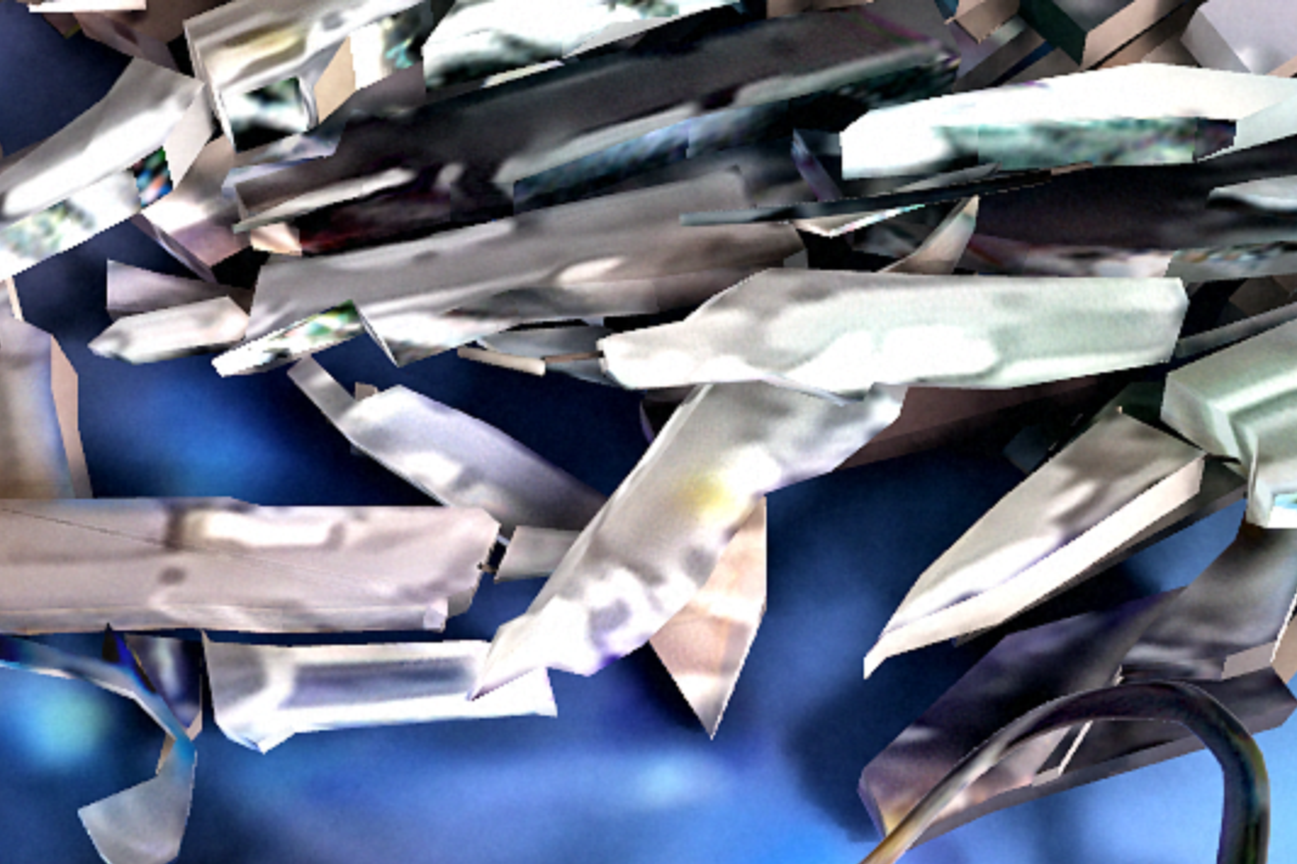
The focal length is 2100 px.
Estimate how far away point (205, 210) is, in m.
0.356
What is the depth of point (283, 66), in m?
0.346
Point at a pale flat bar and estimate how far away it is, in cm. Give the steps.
Position in the image: (962, 320)
Opposite edges: (901, 386), (903, 275)
Apparent span = √((903 − 901)² + (386 − 275)²) = 111 px
Physical span ≈ 1.7 cm
Depth = focal length × physical span / apparent span = 2100 × 1.7 / 111 = 32.2 cm
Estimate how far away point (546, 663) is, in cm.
31.4
